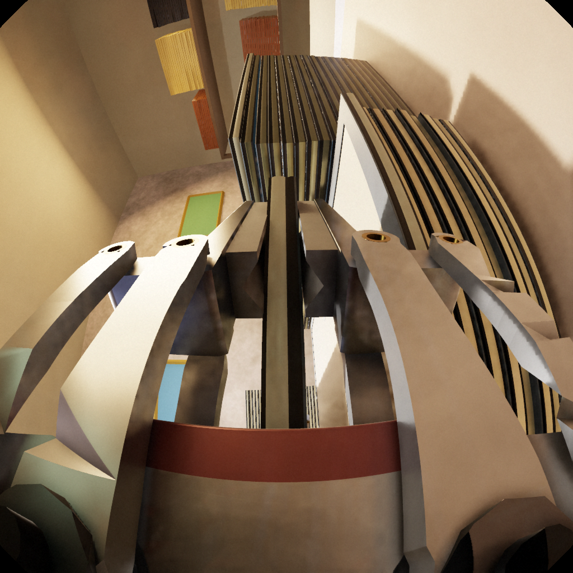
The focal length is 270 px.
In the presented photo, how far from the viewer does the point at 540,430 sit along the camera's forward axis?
7.3 cm

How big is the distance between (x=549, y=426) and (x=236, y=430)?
0.15 metres

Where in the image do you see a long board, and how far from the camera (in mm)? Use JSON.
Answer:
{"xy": [278, 325], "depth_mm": 71}

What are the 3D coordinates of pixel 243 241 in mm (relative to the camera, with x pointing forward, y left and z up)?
(68, 11, 12)

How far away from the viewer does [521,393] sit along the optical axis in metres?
0.08

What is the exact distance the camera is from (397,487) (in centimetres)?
1.5

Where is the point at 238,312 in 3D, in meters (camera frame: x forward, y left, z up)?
(0.070, 0.013, -0.007)

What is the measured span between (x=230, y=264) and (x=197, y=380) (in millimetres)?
28

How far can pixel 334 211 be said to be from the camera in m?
0.09

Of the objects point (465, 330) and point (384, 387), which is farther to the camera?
point (465, 330)

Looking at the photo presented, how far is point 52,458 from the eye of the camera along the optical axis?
12 millimetres

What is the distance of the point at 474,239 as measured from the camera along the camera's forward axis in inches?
4.61

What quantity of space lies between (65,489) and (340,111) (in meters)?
0.23

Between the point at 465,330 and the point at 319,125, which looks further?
the point at 319,125

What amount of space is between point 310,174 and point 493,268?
19.2cm

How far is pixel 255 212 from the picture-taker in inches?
3.79

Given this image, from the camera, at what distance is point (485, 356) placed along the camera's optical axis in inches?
3.65

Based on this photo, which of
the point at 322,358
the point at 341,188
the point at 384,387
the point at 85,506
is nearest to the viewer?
the point at 85,506
